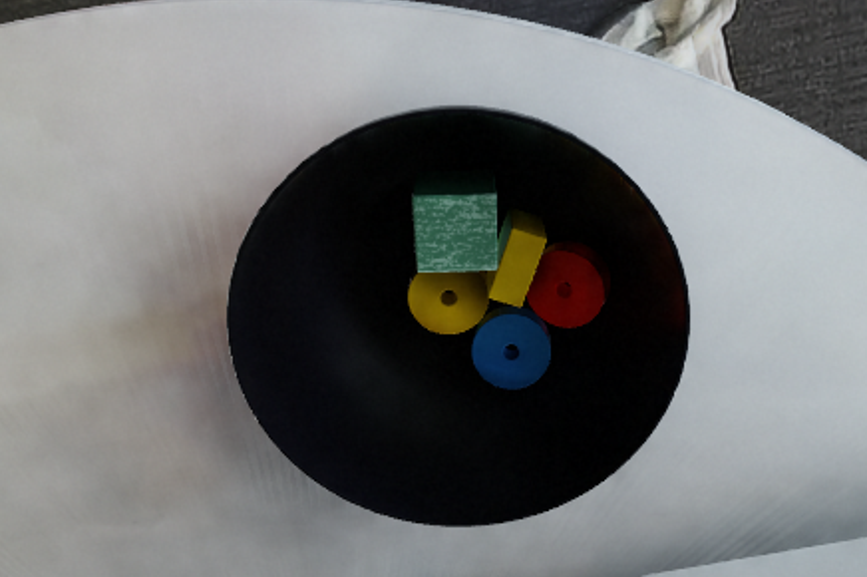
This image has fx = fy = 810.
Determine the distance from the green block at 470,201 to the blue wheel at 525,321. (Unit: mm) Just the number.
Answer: 68
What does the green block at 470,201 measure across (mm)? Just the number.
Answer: 32
